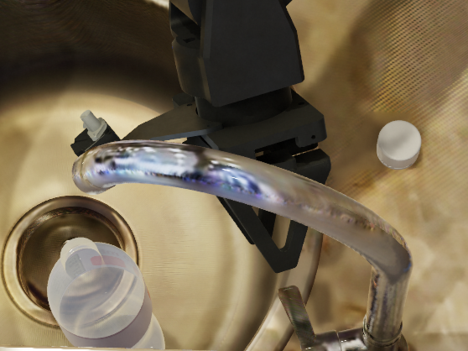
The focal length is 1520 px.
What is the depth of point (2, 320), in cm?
122.7
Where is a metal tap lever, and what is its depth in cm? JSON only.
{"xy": [304, 331], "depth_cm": 98.6}
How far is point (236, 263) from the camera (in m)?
1.230
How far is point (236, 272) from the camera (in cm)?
122.7
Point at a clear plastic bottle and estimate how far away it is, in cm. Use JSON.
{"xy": [110, 311], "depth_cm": 104.2}
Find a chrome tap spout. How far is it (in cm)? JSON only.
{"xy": [324, 212], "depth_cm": 75.0}
